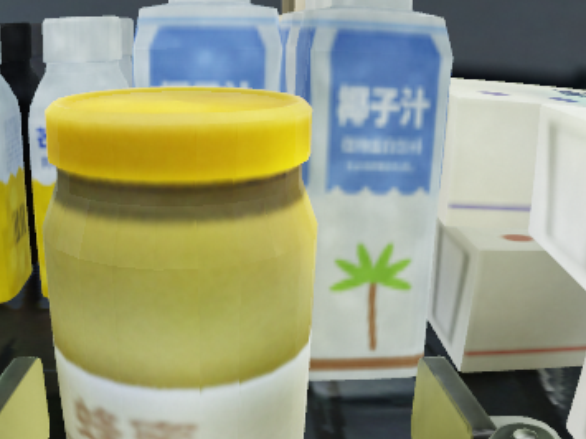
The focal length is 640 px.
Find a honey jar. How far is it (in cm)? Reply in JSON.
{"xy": [152, 304], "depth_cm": 13.1}
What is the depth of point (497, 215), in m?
0.240
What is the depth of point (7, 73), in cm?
31.2
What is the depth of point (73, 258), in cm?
13.5
